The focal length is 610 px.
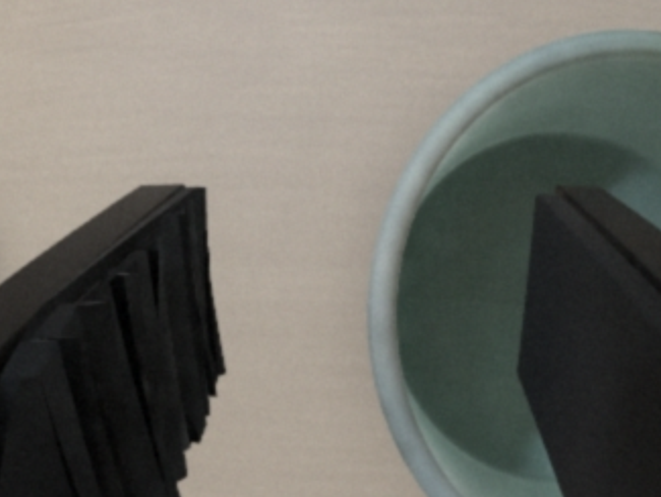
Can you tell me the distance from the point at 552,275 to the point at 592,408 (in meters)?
0.019

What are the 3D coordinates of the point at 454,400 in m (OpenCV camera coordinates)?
(0.034, 0.042, 0.163)

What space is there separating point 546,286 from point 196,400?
0.146 feet

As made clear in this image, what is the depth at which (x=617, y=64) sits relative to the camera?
92mm

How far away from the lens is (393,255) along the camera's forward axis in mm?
87

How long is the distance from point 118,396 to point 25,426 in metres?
0.014

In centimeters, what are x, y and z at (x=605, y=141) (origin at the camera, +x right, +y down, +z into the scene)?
(7.4, -3.0, 15.2)

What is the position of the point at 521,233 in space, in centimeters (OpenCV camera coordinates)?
(5.4, -0.5, 16.7)

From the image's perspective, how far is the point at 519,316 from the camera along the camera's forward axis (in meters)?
0.166

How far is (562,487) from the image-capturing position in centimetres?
5.9

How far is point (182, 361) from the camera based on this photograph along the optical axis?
0.069 metres

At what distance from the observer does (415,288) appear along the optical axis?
0.166 meters

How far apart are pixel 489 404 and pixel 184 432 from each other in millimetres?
115

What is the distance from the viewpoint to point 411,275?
0.165 meters

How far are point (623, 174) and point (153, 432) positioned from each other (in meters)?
0.148

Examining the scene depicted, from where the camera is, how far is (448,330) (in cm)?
16.7

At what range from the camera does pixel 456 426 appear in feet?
0.521

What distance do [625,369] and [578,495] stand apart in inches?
0.69
